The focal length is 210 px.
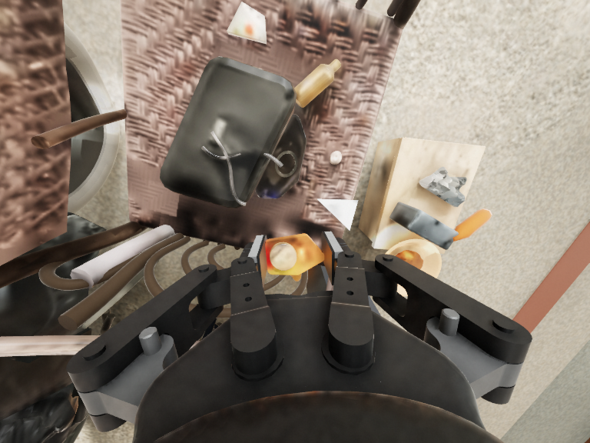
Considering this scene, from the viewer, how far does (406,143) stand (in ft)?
1.867

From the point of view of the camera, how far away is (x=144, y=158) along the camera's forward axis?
1.386ft

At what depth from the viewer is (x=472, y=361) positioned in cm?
6.2

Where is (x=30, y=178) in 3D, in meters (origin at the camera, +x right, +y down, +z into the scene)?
(-0.348, -0.056, 0.276)

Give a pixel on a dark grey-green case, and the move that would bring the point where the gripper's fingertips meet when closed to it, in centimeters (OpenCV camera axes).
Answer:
(254, 120), offset (-6.3, -17.8, 17.7)

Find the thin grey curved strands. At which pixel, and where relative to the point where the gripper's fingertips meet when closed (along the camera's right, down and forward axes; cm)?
(230,165), offset (-10.8, -11.2, 19.6)

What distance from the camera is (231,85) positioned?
1.035ft

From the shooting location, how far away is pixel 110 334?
6.8 centimetres

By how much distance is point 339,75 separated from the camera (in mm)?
386

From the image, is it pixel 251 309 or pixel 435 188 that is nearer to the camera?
pixel 251 309

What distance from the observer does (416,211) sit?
0.520 meters

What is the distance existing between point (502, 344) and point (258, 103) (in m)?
0.359

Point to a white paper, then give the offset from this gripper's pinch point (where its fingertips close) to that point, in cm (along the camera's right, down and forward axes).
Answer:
(348, 206), offset (11.6, -5.2, 30.3)

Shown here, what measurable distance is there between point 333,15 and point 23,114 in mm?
471

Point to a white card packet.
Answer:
[250, 20]

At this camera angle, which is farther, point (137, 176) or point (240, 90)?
point (137, 176)

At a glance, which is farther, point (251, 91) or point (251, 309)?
point (251, 91)

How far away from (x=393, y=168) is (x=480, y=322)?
0.598 m

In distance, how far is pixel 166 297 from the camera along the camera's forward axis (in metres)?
0.085

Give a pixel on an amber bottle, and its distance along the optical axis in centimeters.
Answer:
(316, 81), 35.7 centimeters

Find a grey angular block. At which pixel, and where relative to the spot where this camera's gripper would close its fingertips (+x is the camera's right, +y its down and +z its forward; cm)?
(402, 215), offset (29.1, -3.5, 41.7)

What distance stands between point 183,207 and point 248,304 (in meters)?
0.448

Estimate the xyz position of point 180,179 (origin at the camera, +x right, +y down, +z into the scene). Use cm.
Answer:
(-19.4, -7.1, 35.6)
